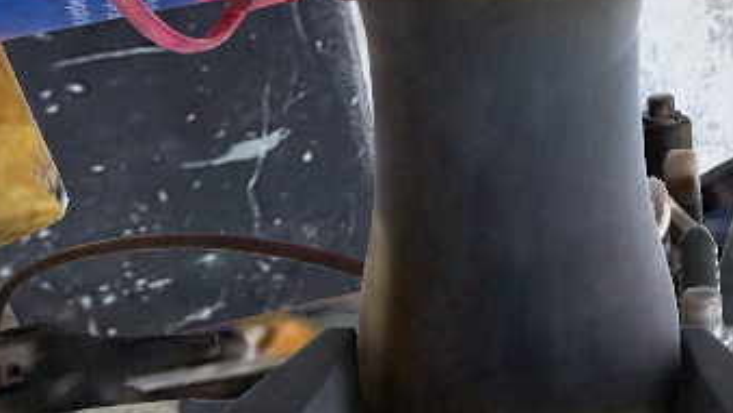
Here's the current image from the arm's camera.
Depth of the screwdriver at [569, 303] from the viewer? 3.8 inches or so.
When you look at this photo, can you tell me which of the two, the spot at [230, 83] or the spot at [496, 206], is positioned farther away from the camera that took it? I'd go with the spot at [230, 83].
Depth of the spot at [664, 217] from the viewer? Approximately 10.5 inches.
Is the spot at [619, 314] less than 6 inches out from the lens? Reply YES or NO. YES
What is the distance between the camera and the spot at [532, 122]? Approximately 3.4 inches.
When you look at this picture and think about how far things are from the camera, which would you say is nearer, the spot at [420, 152] or the spot at [280, 221]? The spot at [420, 152] is nearer the lens.
What's the as-the-crow-flies distance from the spot at [496, 206] to the screwdriver at [569, 303]? Somewhere around 0.5 inches.
